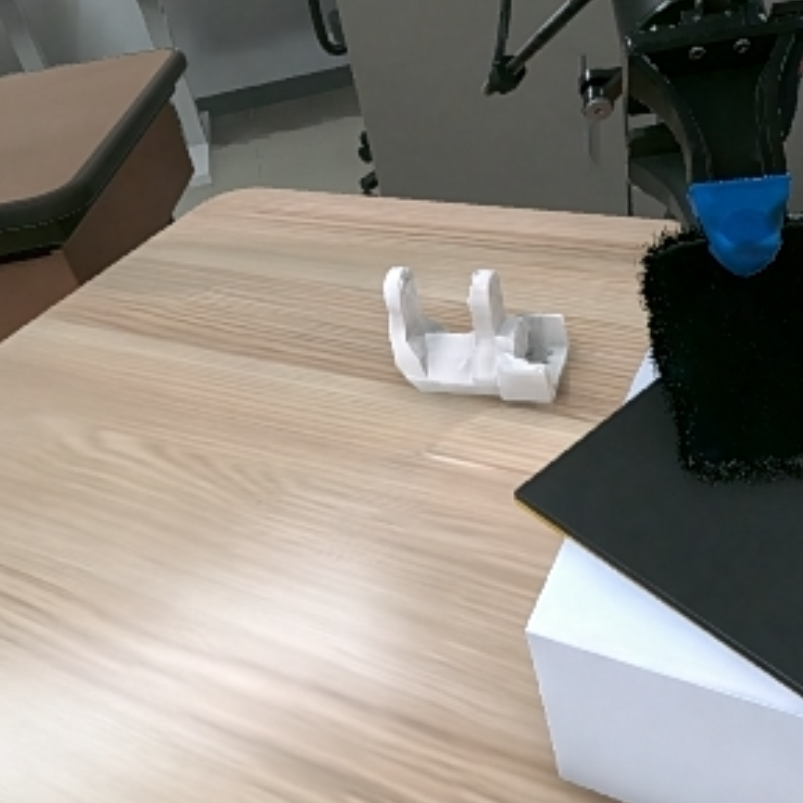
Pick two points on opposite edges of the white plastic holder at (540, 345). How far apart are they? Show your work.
Physical size ≈ 9.3 cm
Edges: (389, 325), (569, 340)
Size in pixels = sqrt((569 - 389)^2 + (340 - 325)^2) = 181 px
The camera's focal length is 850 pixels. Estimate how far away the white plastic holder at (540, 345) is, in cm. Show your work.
Depth = focal length * physical size / size in pixels = 850 * 9.3 / 181 = 43.7 cm
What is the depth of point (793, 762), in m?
0.204
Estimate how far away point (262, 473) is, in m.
0.404
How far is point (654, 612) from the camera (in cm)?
21.7
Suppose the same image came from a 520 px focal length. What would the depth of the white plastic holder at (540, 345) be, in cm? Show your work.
Depth = focal length * physical size / size in pixels = 520 * 9.3 / 181 = 26.7 cm
